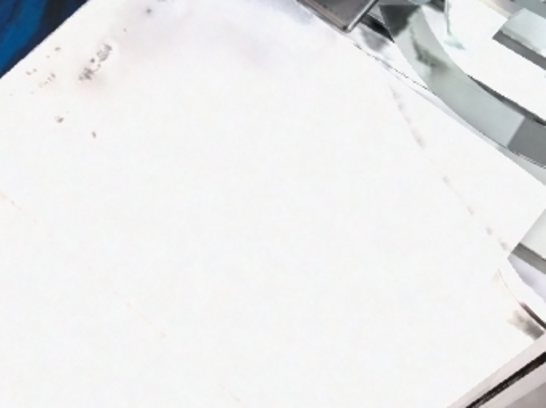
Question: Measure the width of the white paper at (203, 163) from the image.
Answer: 20.9cm.

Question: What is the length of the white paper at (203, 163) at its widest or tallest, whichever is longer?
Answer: 29.4cm.

